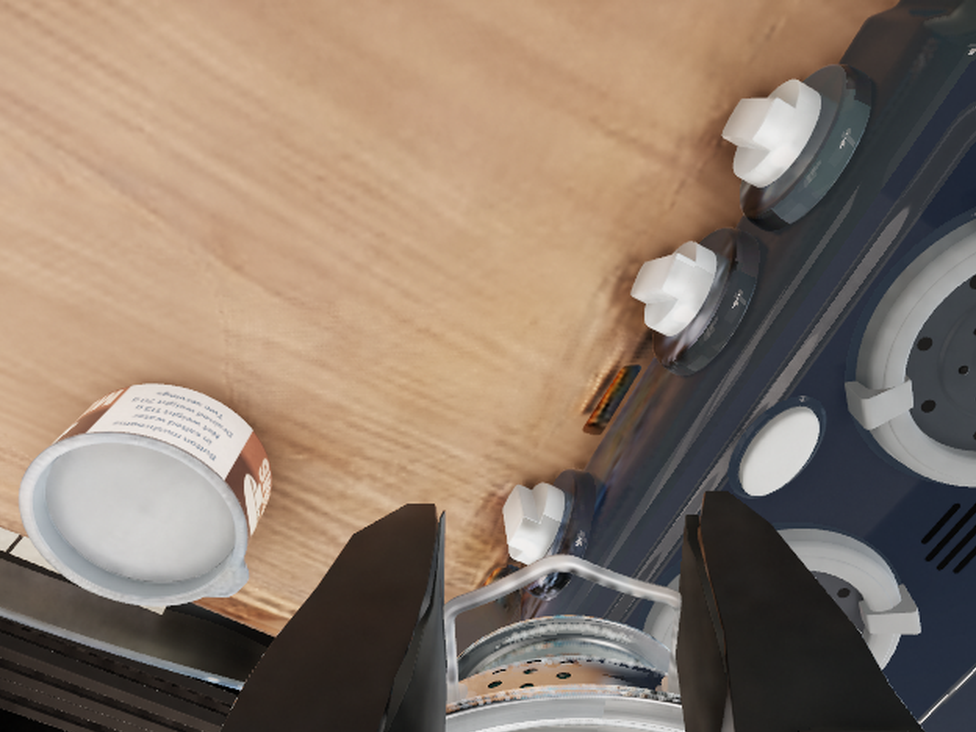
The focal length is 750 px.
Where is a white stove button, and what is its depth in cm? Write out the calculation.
Position in the image: (779, 449)
Endpoints: (742, 488), (814, 416)
Apparent size = sqrt((814 - 742)^2 + (488 - 416)^2) = 102 px
Physical size: about 2.8 cm
Depth = focal length * physical size / apparent size = 750 * 2.8 / 102 = 20.6 cm
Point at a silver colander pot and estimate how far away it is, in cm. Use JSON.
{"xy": [618, 649], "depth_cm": 15.7}
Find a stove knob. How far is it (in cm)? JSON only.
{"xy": [787, 114], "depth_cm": 18.3}
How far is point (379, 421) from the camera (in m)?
0.252
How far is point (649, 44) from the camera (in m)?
0.202
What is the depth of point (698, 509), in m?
0.218
